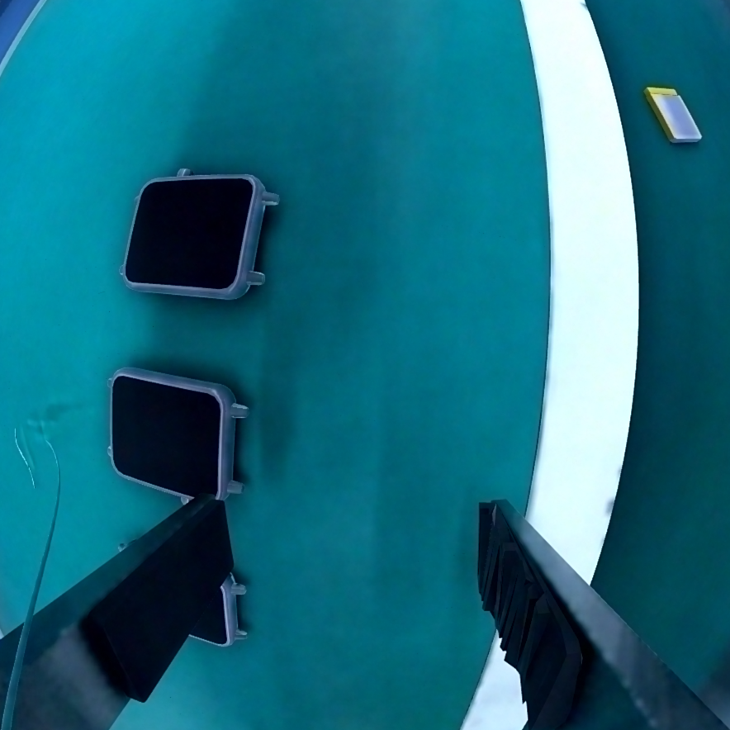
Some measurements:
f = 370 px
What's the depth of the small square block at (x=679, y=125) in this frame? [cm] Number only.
9.5
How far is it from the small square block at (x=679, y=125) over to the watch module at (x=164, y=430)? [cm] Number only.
23.6
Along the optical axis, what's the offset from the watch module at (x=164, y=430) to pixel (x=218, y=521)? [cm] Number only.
-3.2
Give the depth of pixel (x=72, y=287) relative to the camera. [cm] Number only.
11.6
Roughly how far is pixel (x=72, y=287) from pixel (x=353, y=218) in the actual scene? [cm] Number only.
11.7
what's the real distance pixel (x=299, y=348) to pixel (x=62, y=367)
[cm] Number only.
10.6
